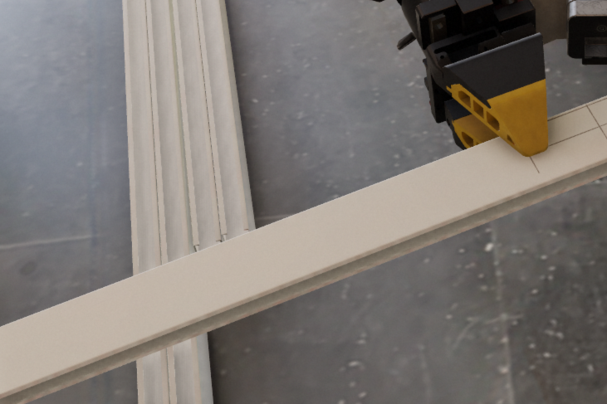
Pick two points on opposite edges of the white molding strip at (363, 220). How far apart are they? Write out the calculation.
Physical size ~ 4.3 cm
Edges: (352, 192), (380, 264)
Apparent size = sqrt((380 - 352)**2 + (264 - 192)**2) = 77 px
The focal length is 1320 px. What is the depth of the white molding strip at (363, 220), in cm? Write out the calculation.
Depth = focal length * physical size / apparent size = 1320 * 4.3 / 77 = 73.7 cm
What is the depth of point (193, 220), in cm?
86.2
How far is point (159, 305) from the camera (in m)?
0.706
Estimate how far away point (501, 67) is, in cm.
74.8
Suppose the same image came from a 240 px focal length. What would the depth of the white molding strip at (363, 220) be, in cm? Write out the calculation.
Depth = focal length * physical size / apparent size = 240 * 4.3 / 77 = 13.4 cm
